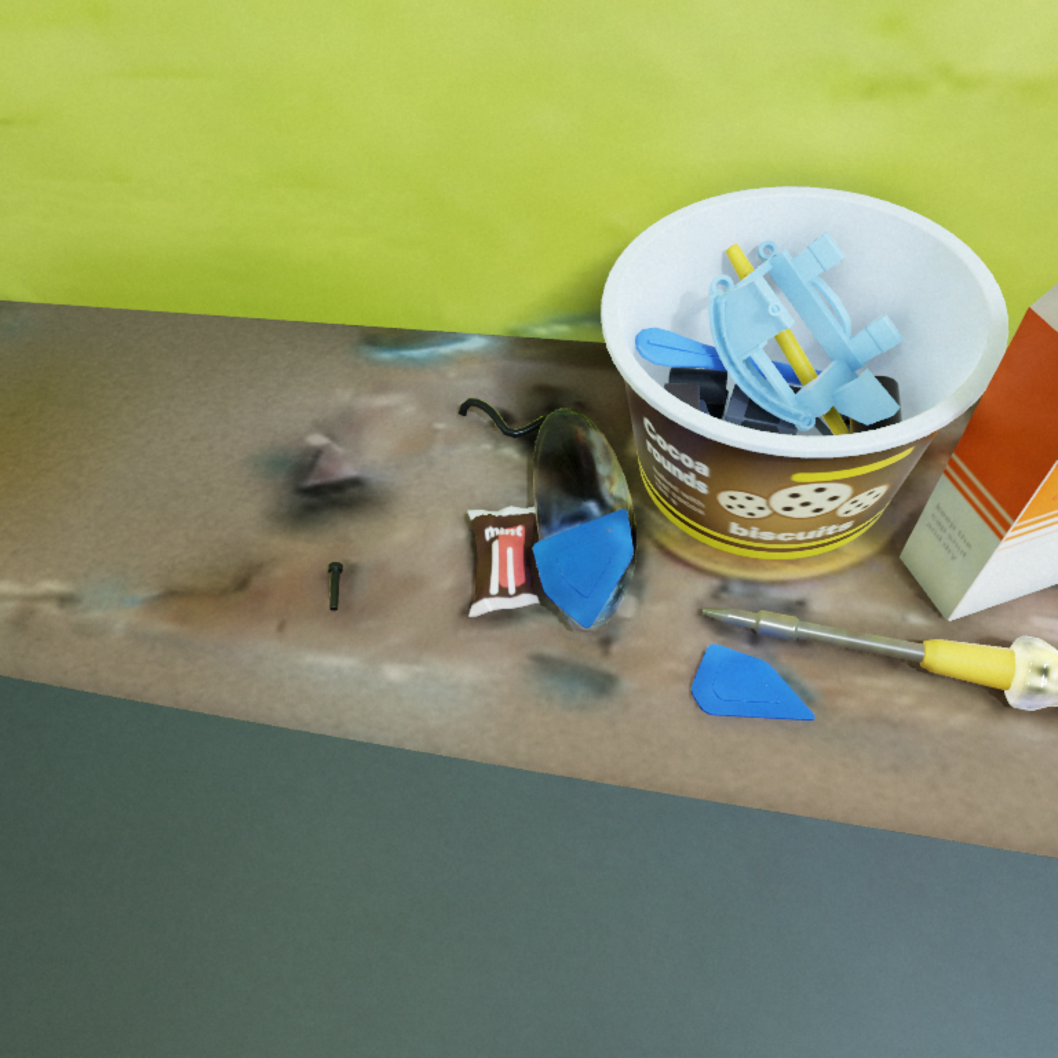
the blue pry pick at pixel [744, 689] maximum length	3.4 centimetres
